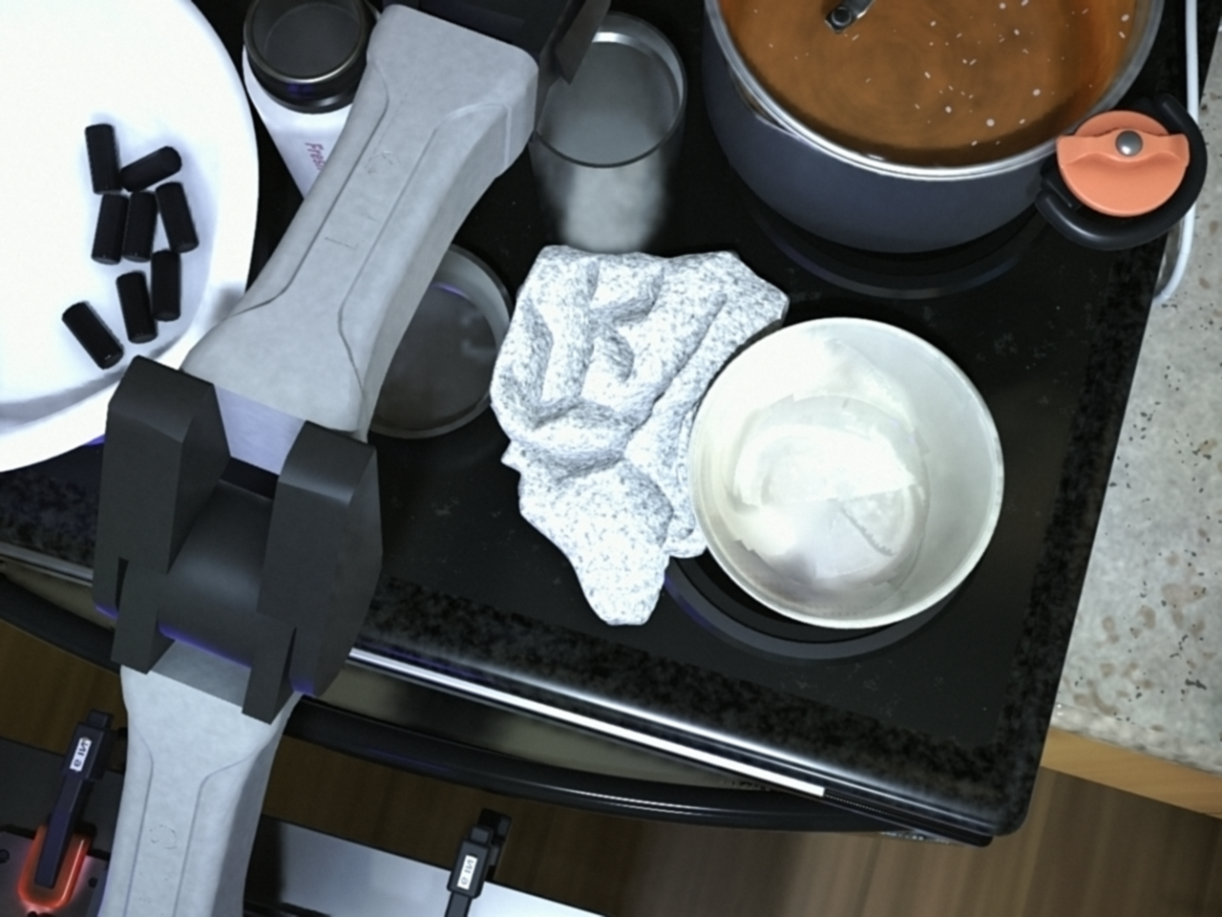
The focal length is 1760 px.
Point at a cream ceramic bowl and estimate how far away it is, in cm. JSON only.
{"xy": [809, 435], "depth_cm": 94.4}
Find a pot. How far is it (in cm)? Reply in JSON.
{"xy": [898, 218], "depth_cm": 90.2}
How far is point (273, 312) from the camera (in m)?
0.62
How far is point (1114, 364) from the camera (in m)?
0.96
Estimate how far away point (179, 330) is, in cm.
95.7
